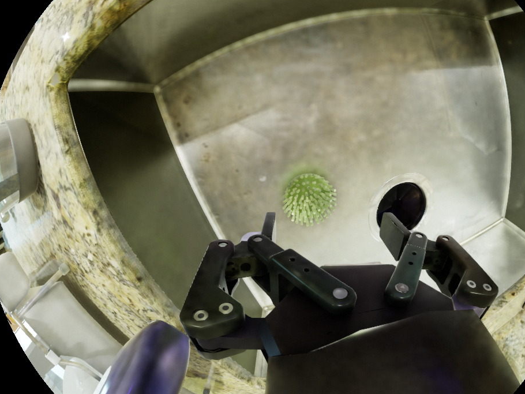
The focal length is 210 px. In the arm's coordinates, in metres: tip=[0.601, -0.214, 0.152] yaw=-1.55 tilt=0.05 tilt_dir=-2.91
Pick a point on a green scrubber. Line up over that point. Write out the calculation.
Green scrubber: at (310, 188)
Going straight down, the gripper lands at: (318, 189)
Gap right in the image ≈ -0.009 m
Gap up in the image ≈ 0.001 m
Image right, in the arm's axes = (cos(yaw), sin(yaw)) = (cos(-1.55), sin(-1.55)) = (0.021, -1.000)
Image up, in the arm's axes = (-sin(yaw), cos(yaw)) = (1.000, 0.021)
Move = gap right * image right + gap up * image up = -0.009 * (0.021, -1.000) + 0.001 * (1.000, 0.021) = (0.001, 0.009) m
New position = tip + move = (0.601, -0.214) + (0.001, 0.009) = (0.602, -0.205) m
Distance to move = sqrt(0.001^2 + 0.009^2) = 0.009 m
Lined up already (within 0.02 m)? 0.009 < 0.02, so yes
